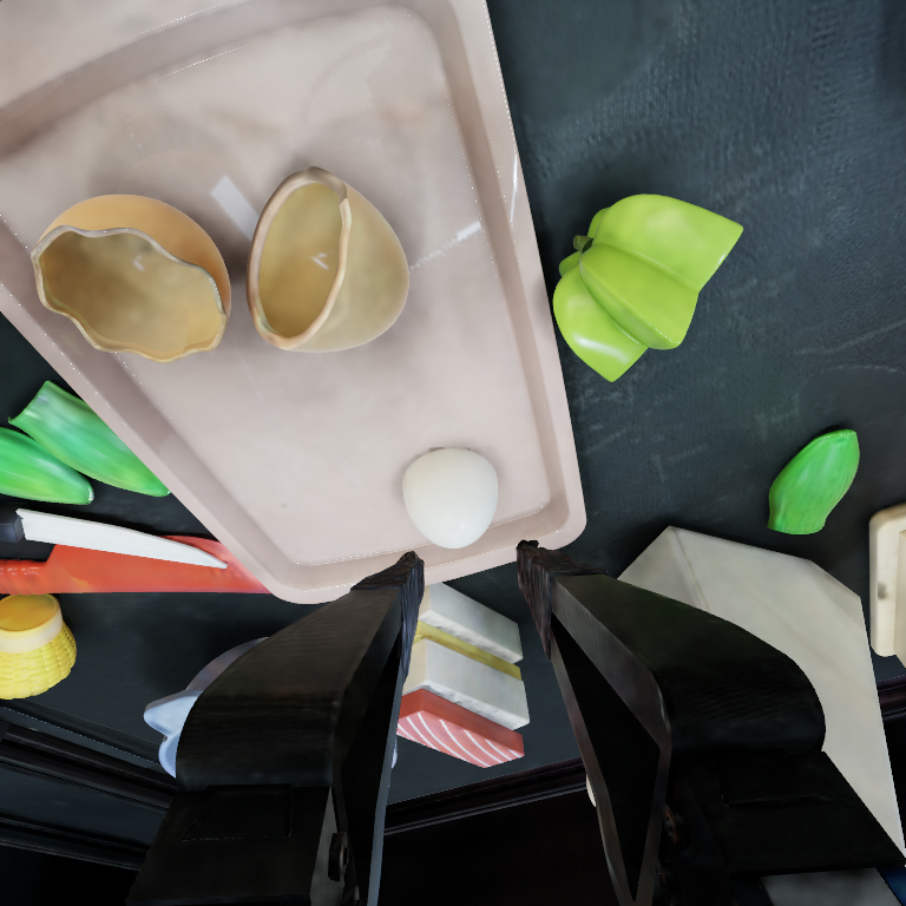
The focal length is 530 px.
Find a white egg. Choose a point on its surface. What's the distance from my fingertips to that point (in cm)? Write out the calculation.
Where the fingertips would meet: pixel (469, 558), depth ~ 14.6 cm
White egg: pixel (445, 483), depth ~ 19.8 cm
Ahead = object depth - fingertip depth = 19.8 - 14.6 = 5.2 cm
Right of the fingertips ~ -0.7 cm
Down from the fingertips ~ -1.8 cm
Distance = sqrt(ahead**2 + right**2 + down**2) = sqrt(5.2**2 + (-0.7)**2 + (-1.8)**2) = 5.5 cm
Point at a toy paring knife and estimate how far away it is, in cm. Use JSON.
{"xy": [59, 532], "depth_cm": 22.1}
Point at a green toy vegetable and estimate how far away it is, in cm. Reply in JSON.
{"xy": [814, 465], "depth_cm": 22.0}
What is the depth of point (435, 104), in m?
0.133
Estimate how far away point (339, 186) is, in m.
0.124
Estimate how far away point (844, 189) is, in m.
0.155
